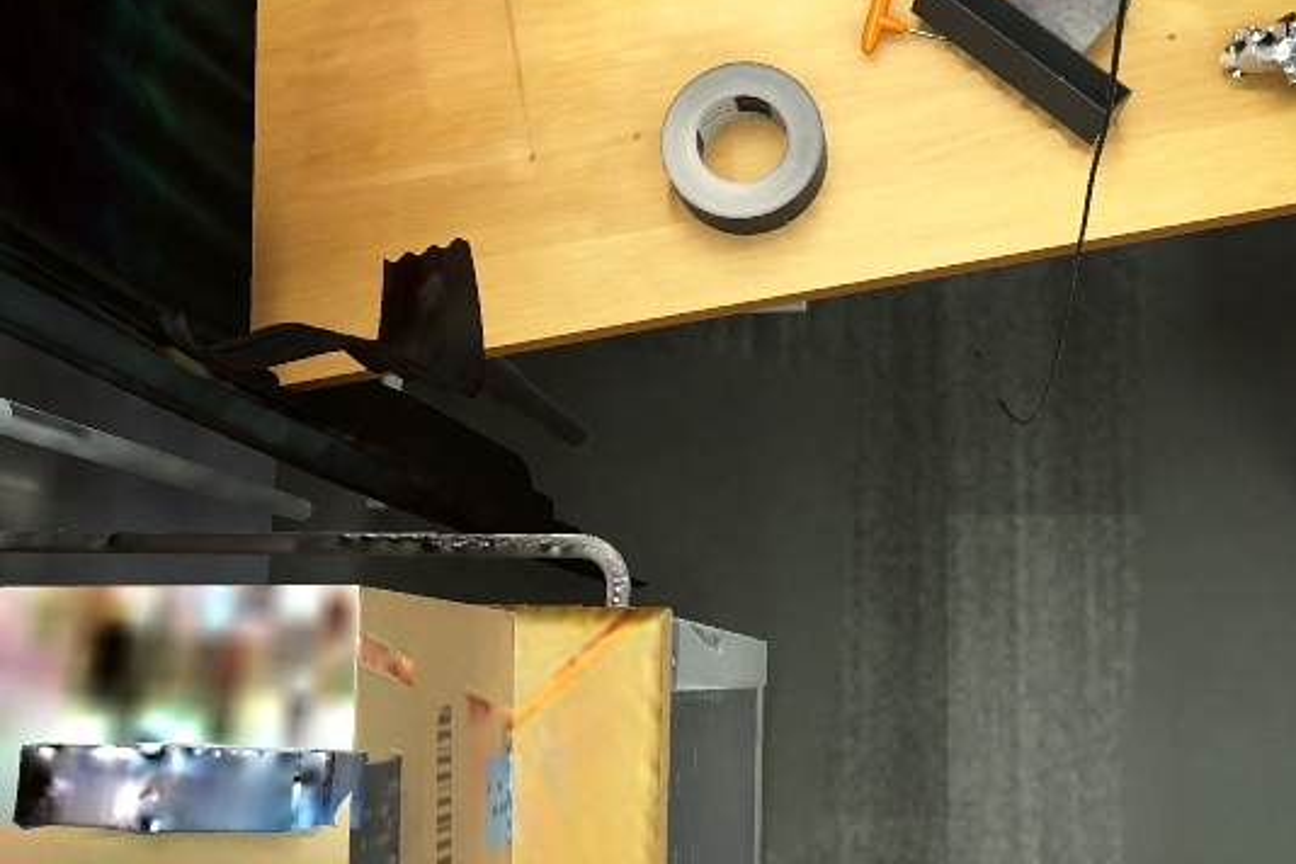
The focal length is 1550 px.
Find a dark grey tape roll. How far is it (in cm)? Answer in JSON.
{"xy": [683, 163], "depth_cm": 118.3}
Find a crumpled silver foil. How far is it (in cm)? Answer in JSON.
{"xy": [1282, 54], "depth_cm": 114.8}
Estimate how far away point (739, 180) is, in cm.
122.4
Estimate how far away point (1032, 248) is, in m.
1.189
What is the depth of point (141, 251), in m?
1.472
